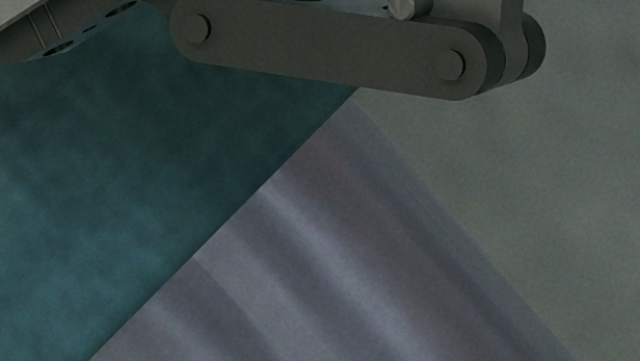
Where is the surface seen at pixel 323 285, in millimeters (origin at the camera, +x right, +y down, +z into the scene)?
(1, 36, 842)

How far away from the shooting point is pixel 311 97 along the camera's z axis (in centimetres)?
50.4

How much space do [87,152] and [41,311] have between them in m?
0.03

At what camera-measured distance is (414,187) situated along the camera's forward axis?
2.891 feet

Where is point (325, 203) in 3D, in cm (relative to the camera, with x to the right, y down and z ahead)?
(0.2, 0.8, 84.6)

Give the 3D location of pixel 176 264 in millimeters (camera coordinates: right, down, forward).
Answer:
(-29, 17, 495)

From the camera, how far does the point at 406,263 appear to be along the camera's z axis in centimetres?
85.0

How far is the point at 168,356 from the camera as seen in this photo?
848 millimetres

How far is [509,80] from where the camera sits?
0.41m

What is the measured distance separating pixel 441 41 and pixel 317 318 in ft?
1.48

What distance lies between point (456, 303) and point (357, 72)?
1.482 ft

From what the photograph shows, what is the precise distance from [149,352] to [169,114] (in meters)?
0.36

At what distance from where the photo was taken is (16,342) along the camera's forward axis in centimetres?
48.5

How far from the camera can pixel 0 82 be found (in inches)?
19.38

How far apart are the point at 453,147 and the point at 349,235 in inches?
16.55

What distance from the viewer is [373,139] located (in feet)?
2.89

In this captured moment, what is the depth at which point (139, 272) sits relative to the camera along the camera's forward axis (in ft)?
1.61
